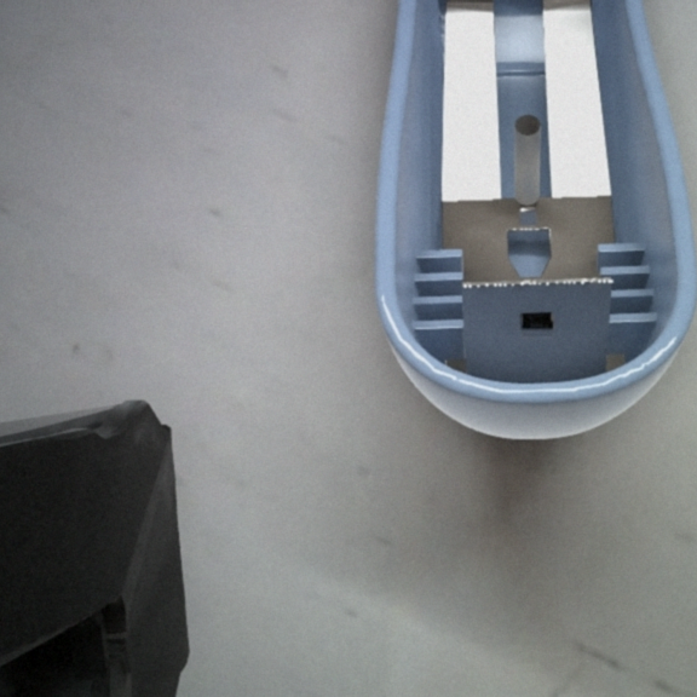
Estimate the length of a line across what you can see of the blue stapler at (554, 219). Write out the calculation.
Actual size: about 2.6 cm
Edge pixels: (376, 219), (691, 219)
Size in the image = 691 - 376 = 315 px
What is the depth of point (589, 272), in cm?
13.4
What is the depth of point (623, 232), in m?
0.14
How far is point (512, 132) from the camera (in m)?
0.15
